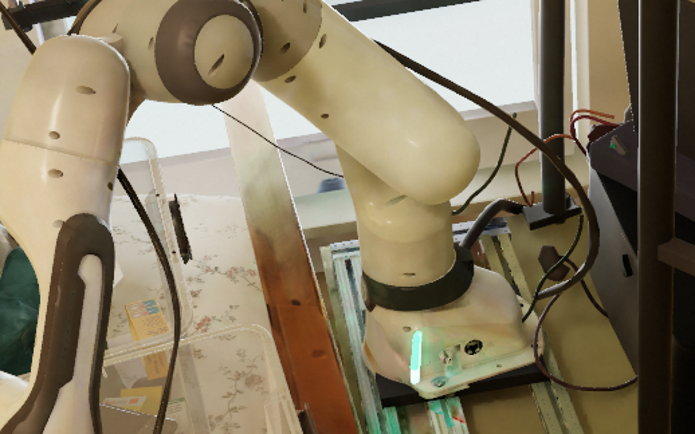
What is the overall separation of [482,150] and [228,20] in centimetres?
134.4

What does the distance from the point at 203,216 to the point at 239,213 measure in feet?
0.208

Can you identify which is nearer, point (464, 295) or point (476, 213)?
point (464, 295)

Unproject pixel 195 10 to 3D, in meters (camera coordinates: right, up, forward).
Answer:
(-0.138, 0.188, 1.397)

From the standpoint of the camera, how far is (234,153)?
2208mm

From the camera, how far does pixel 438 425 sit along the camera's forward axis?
181.3 cm

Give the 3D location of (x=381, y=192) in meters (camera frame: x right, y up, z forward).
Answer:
(0.039, 0.028, 1.752)

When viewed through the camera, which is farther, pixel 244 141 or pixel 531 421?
pixel 244 141

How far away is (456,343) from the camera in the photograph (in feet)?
6.000

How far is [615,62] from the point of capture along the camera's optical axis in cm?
257.0

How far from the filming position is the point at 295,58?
1.541 metres

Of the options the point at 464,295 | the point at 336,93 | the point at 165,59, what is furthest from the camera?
the point at 464,295

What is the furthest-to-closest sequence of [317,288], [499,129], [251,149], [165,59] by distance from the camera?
[499,129], [251,149], [317,288], [165,59]

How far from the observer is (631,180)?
187.3 centimetres

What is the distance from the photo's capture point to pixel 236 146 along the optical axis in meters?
2.221

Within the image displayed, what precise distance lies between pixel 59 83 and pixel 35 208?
11.5 centimetres

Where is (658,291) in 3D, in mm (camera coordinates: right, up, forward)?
(303, -73, 1501)

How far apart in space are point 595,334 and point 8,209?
2.825 ft

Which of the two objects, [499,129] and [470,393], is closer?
[470,393]

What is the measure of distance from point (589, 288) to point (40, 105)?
0.907 metres

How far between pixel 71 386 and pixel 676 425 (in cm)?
74.4

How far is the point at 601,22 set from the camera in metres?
2.522

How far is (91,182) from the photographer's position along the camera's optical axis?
1392mm
